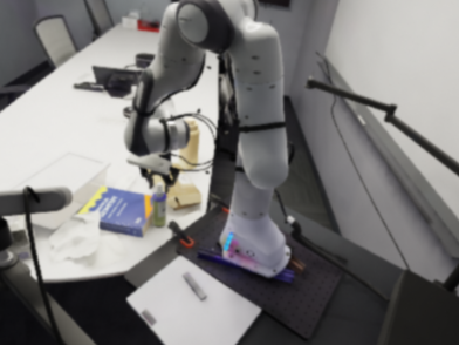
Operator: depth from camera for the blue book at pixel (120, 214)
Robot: ~1185 mm.
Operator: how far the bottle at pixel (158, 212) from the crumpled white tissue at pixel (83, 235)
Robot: ~251 mm.
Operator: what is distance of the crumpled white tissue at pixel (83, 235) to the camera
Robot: ~1087 mm.
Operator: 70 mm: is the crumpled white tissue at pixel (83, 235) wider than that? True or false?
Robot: True.
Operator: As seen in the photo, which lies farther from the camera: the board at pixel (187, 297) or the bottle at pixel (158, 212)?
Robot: The bottle.
